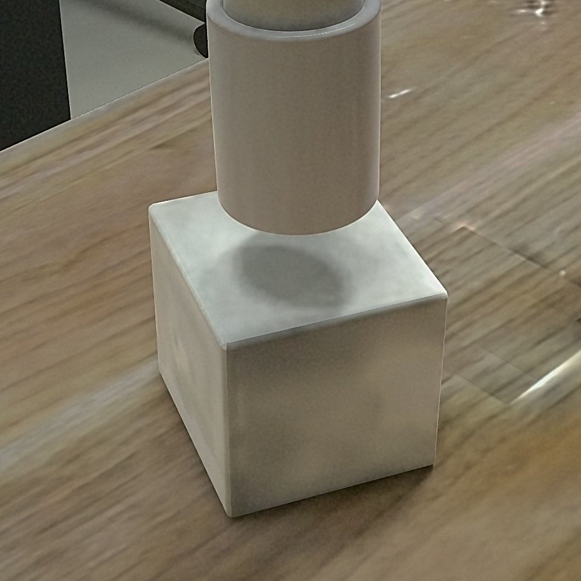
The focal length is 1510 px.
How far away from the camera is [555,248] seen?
41.6 cm

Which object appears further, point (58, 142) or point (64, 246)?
point (58, 142)

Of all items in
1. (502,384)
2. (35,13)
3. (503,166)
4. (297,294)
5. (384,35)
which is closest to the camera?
(297,294)

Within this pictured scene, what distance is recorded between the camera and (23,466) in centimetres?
34.7

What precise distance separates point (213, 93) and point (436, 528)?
4.26 inches

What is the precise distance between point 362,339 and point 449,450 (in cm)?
5.0

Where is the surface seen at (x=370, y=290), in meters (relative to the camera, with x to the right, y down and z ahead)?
(0.017, 0.000, 0.318)

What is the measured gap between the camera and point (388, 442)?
0.337m

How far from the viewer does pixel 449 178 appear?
444 mm

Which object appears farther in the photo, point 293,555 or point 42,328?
point 42,328

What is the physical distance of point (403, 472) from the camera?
0.346 metres

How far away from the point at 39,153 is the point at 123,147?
0.025 meters

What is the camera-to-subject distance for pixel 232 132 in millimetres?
294

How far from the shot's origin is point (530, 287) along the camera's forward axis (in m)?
0.401

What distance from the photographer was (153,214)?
341 millimetres

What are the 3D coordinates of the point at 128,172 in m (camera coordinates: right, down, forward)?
(-0.048, -0.035, 0.446)

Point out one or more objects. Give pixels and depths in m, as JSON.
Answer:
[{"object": "white pipe", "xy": [268, 151], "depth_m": 0.291}, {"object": "white cube", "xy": [281, 390], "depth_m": 0.316}]

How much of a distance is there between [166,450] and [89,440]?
0.73 inches
